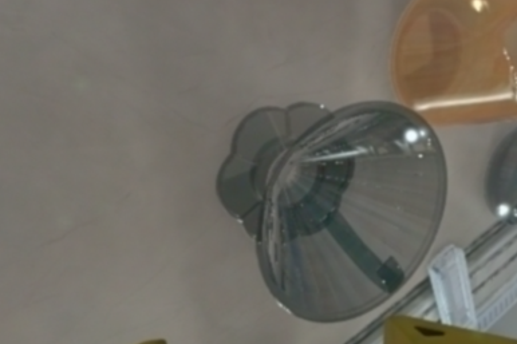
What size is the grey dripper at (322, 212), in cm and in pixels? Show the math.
True span: about 12.0 cm
Opposite edges: (229, 214), (444, 210)
Span in the image = sqrt((444 - 229)^2 + (214 - 210)^2) = 215 px
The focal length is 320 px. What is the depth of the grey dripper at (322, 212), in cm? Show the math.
Distance = focal length * true span / span in the image = 320 * 12.0 / 215 = 17.9 cm
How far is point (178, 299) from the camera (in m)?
0.203
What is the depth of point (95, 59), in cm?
15.1
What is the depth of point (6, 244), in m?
0.154
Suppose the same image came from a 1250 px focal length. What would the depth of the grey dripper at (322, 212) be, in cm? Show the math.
Distance = focal length * true span / span in the image = 1250 * 12.0 / 215 = 69.8 cm
